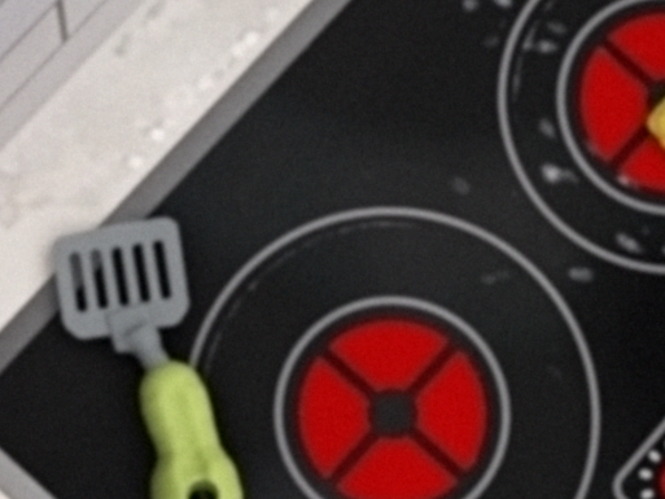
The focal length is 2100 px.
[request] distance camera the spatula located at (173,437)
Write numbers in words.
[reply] Five hundred thirty-nine millimetres.
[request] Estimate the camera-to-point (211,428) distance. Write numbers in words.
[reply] Five hundred forty-four millimetres.
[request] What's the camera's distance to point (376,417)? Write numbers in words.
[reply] Five hundred sixty-one millimetres.
